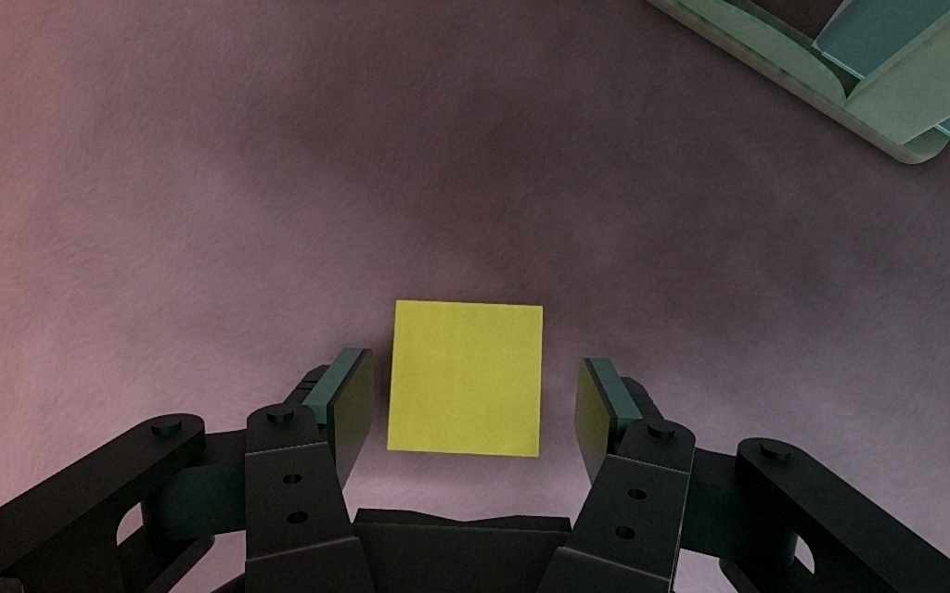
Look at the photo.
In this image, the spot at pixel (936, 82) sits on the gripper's right.
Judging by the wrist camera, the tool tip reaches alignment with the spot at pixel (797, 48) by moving up.
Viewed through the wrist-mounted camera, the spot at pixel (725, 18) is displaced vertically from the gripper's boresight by 98 mm up.
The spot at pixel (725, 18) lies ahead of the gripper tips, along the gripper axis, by 54 mm.
